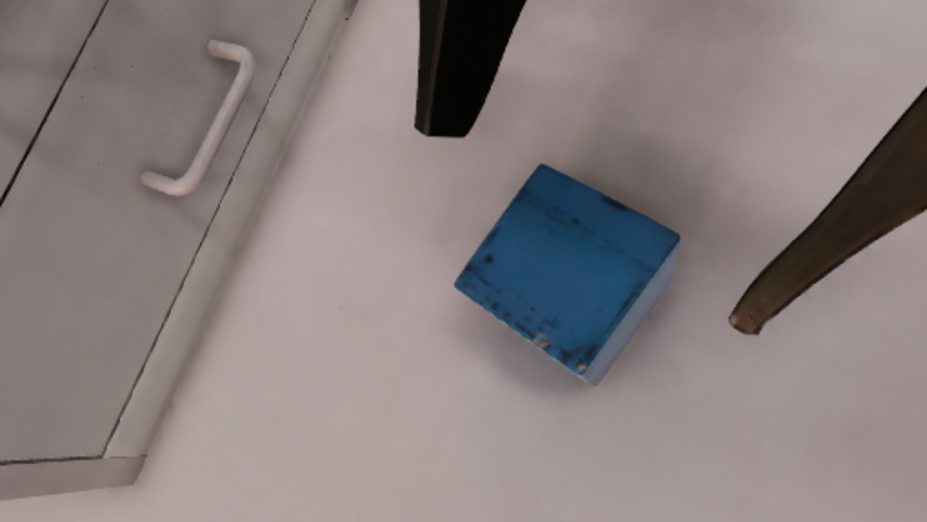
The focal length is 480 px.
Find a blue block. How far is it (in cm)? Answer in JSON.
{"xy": [586, 268], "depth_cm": 14.3}
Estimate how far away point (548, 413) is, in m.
0.185
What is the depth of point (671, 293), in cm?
18.1
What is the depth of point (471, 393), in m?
0.197
